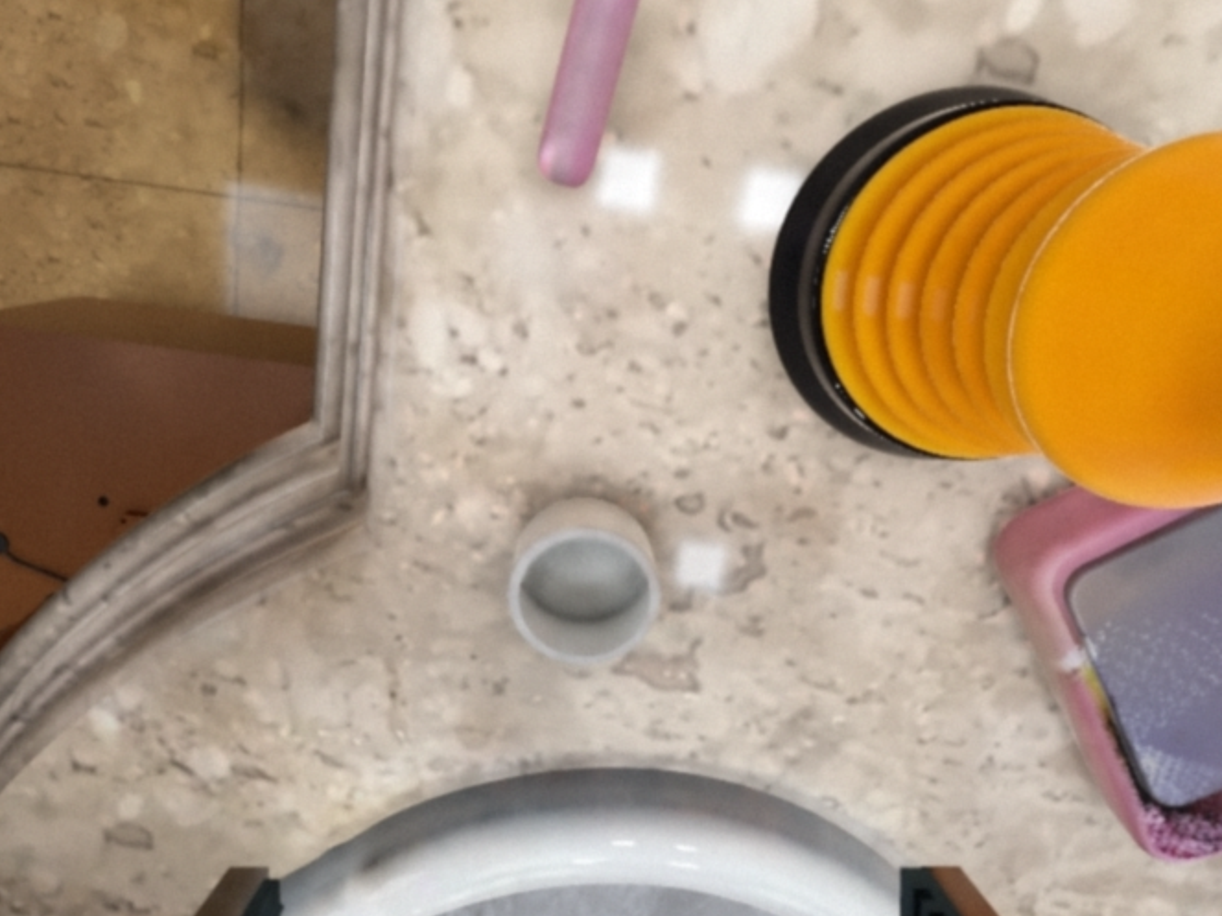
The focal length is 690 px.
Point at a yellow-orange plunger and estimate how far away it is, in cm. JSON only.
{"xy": [1055, 343], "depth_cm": 10.6}
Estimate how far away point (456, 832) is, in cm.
20.8
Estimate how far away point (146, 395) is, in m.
0.739
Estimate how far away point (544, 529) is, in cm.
18.2
